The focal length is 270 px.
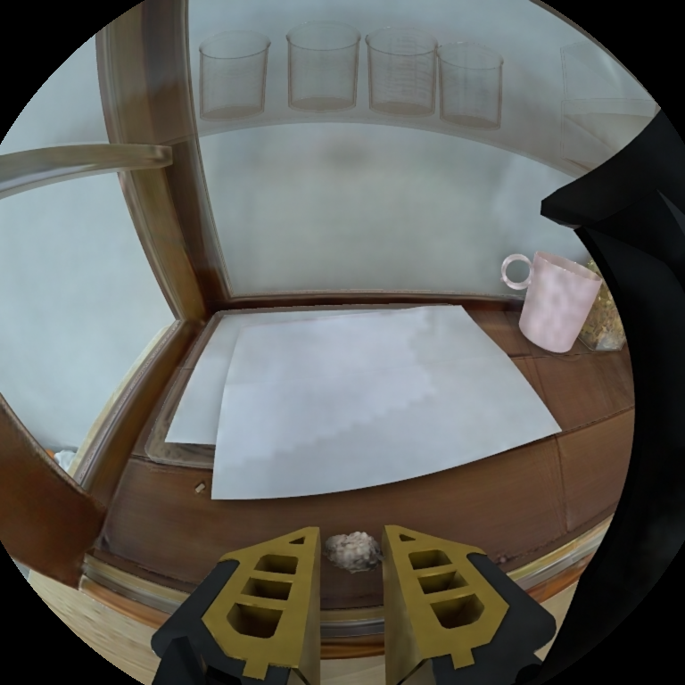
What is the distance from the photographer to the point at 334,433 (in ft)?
0.48

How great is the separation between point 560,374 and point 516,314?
12.1 cm

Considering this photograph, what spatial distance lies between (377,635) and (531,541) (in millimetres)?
91

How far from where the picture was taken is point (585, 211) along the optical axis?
1.1cm

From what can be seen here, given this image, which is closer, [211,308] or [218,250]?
[218,250]

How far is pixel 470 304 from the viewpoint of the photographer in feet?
0.97

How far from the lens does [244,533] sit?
0.10 m

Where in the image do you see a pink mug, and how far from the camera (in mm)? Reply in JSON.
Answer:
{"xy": [566, 304], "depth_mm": 198}

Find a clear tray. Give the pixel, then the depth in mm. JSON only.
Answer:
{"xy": [183, 450], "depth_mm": 132}

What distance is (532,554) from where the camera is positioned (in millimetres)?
85

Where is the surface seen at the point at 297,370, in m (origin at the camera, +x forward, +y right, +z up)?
(0.185, -0.031, -0.019)

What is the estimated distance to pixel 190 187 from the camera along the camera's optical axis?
176 millimetres

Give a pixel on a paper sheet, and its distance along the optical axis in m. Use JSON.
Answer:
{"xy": [432, 376], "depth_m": 0.182}

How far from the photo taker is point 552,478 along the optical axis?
0.12 meters

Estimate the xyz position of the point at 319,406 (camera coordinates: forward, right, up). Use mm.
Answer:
(161, -14, -38)

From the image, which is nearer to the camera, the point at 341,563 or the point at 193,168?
the point at 341,563

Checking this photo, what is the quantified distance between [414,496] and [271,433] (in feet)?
0.28

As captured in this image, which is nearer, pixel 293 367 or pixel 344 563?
pixel 344 563

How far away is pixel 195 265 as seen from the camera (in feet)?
0.77

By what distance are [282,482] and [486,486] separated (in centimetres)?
11.2
